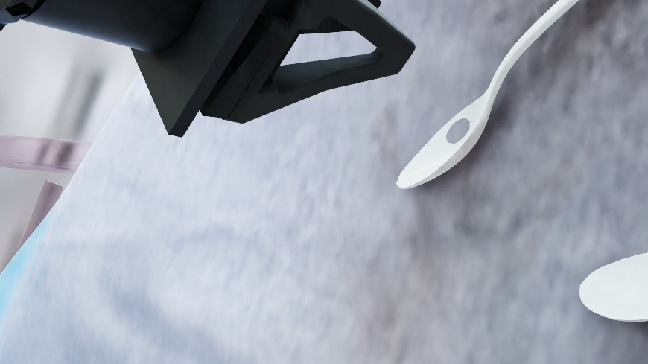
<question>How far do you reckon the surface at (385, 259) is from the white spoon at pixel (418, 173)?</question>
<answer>1.6 inches</answer>
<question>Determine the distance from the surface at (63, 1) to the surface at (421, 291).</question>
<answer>8.8 inches</answer>
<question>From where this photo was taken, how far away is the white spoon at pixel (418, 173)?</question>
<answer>26.9 inches</answer>
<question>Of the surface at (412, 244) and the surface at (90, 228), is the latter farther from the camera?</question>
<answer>Yes</answer>
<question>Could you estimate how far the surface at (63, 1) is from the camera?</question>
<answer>20.6 inches</answer>
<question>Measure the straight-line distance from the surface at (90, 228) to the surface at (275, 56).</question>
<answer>12.9 inches</answer>
